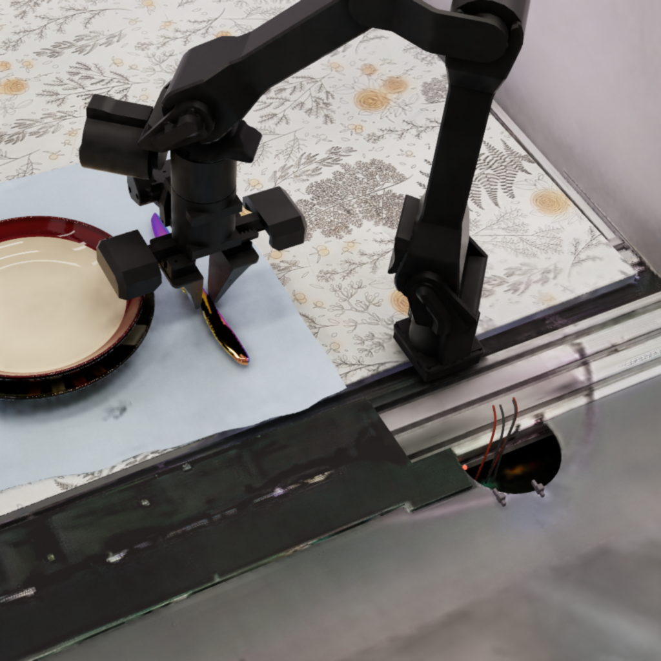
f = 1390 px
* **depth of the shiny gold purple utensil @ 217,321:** 1.31 metres
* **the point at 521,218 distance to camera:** 1.45 metres
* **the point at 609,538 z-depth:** 1.19 metres
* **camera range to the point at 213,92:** 1.10 metres
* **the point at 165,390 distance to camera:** 1.26 metres
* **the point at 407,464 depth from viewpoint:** 1.22 metres
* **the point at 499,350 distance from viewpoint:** 1.34 metres
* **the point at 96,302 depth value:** 1.29 metres
